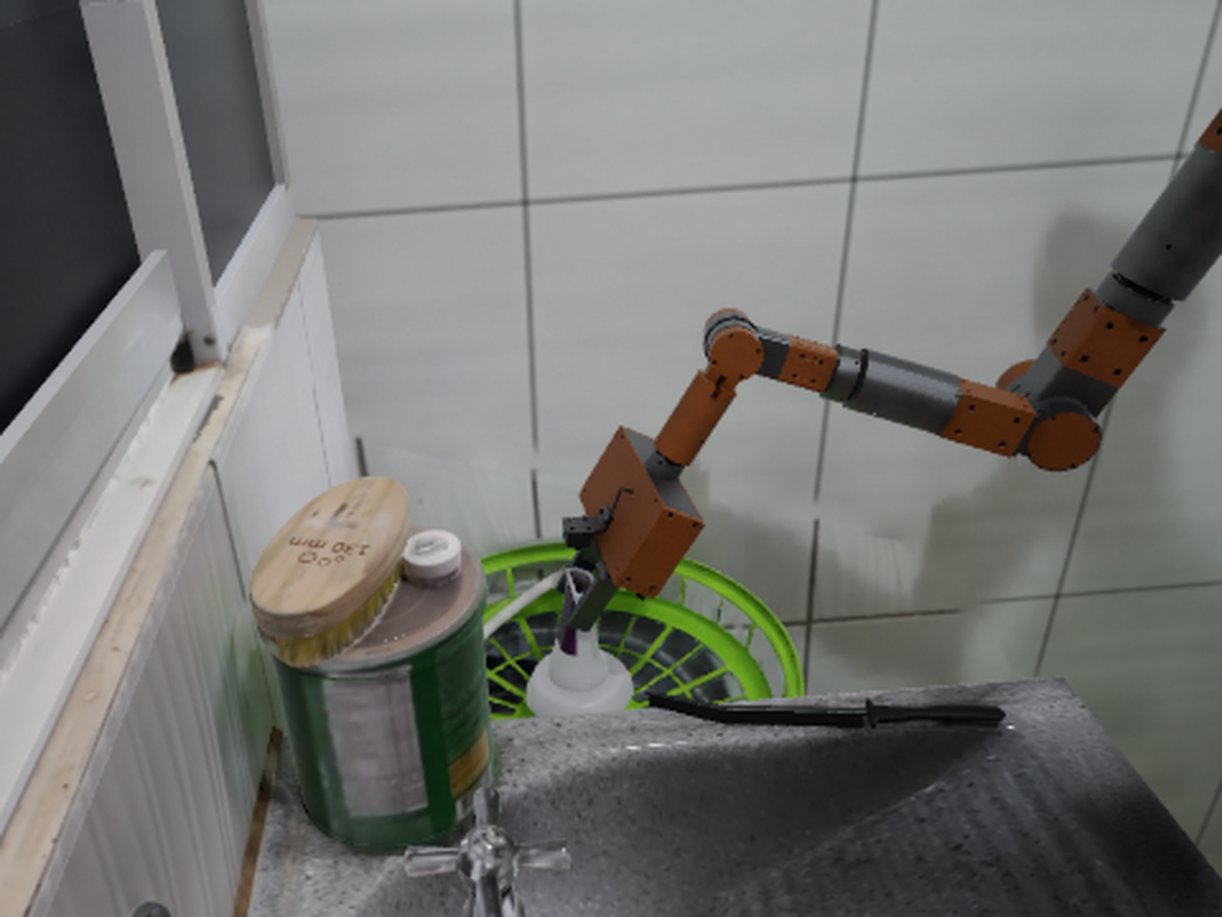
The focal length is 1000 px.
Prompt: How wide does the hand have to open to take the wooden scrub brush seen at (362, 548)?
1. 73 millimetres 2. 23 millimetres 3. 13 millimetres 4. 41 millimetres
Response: 1. 73 millimetres

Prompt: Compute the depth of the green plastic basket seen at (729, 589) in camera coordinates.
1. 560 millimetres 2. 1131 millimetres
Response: 2. 1131 millimetres

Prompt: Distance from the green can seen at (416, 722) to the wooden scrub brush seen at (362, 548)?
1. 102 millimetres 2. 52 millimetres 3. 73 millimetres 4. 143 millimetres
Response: 1. 102 millimetres

